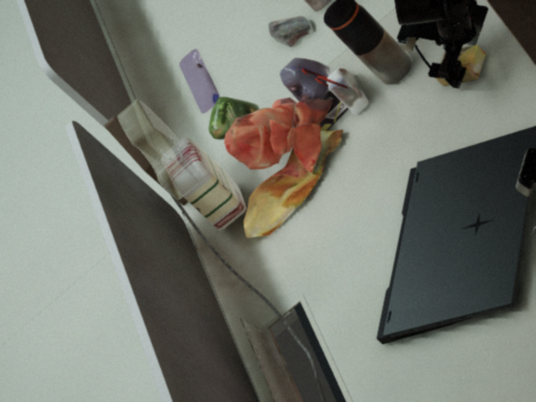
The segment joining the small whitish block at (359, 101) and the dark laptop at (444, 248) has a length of 0.5 m.
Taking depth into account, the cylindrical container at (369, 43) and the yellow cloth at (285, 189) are 0.3 m apart.
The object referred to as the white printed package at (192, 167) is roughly 0.3 m long.
